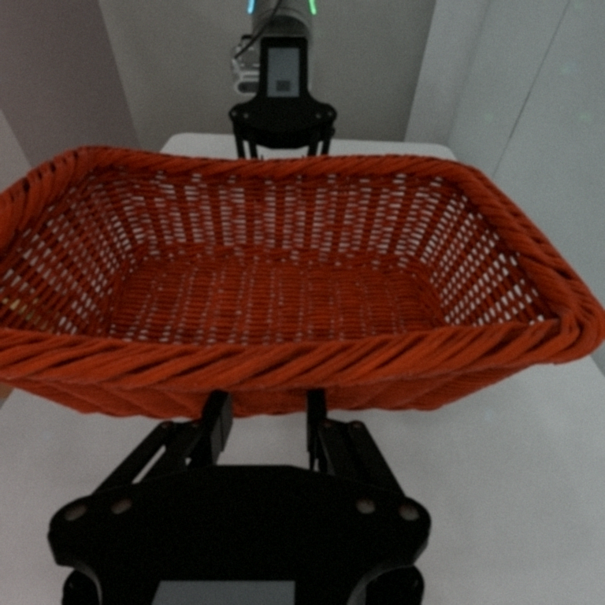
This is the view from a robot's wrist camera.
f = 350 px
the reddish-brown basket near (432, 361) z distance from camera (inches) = 4.9
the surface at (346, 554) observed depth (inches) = 2.9
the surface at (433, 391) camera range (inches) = 6.7
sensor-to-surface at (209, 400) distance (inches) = 5.6
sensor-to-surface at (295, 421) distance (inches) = 11.9
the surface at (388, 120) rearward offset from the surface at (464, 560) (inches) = 22.6
